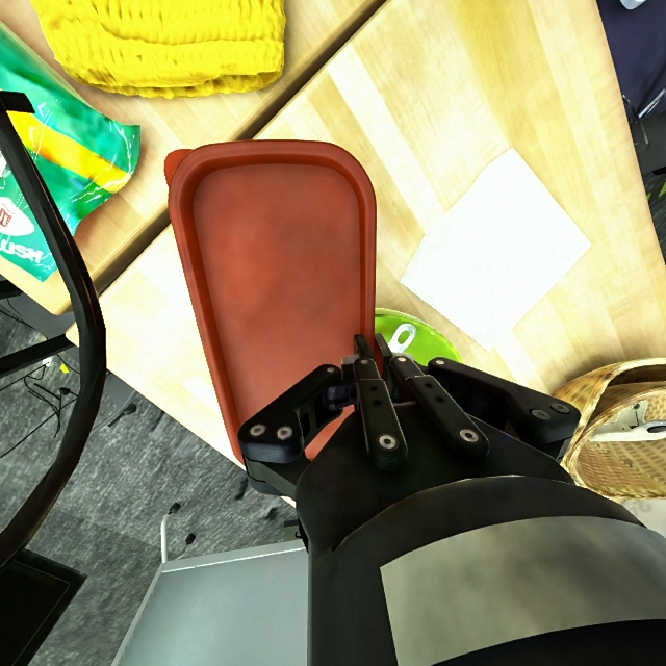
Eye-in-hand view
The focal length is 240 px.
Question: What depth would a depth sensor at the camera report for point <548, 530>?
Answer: 34 mm.

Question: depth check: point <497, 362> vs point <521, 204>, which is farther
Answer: Point <497, 362>.

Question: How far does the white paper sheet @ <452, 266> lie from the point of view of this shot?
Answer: 272 mm.

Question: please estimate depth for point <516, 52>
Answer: 212 mm.

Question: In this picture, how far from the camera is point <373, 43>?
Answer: 205 mm.

